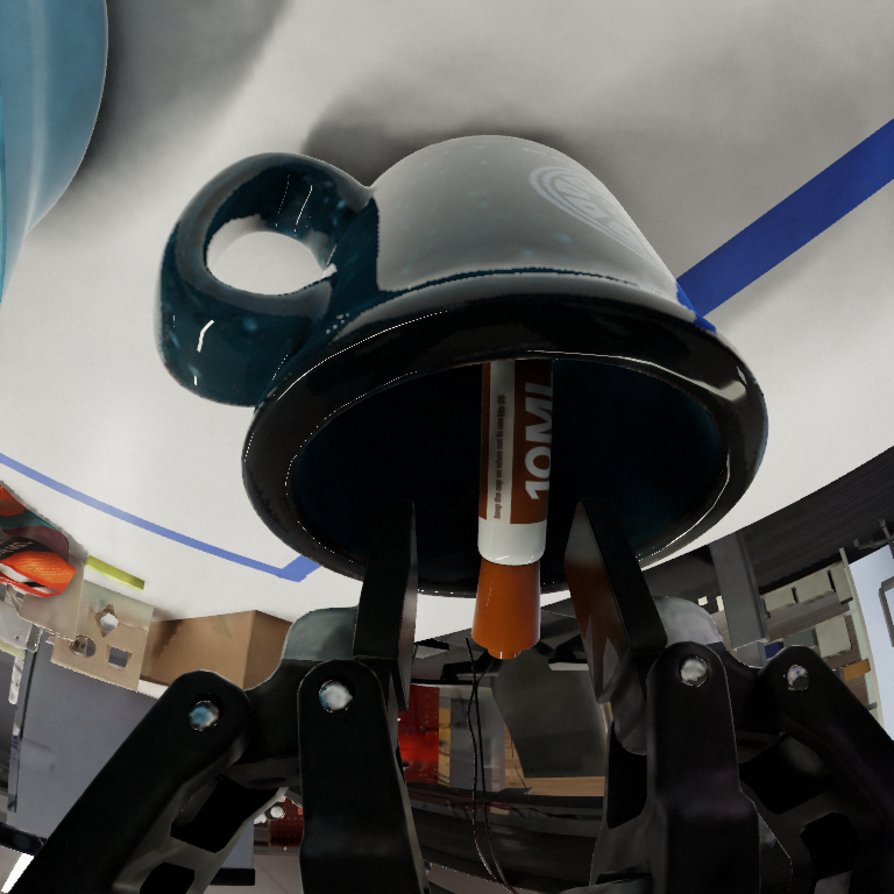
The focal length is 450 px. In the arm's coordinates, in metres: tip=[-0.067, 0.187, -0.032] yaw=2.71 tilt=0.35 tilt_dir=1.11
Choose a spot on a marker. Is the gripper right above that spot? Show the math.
Marker: at (503, 506)
Where the gripper would land: (492, 485)
Gap right in the picture: about 0.003 m
Gap up in the picture: about -0.001 m
Picture right, in the arm's axes = (cos(yaw), sin(yaw)) = (cos(2.71), sin(2.71)) = (-0.908, 0.418)
Picture up, in the arm's axes = (-sin(yaw), cos(yaw)) = (-0.418, -0.908)
Move = gap right * picture right + gap up * picture up = 0.003 * (-0.908, 0.418) + (-0.001) * (-0.418, -0.908) = (-0.002, 0.002) m
New position = tip + move = (-0.067, 0.187) + (-0.002, 0.002) = (-0.069, 0.189) m
Length of the move = sqrt((-0.002)^2 + 0.002^2) = 0.003 m
Lined up (within 0.02 m)? 0.003 < 0.02, so yes
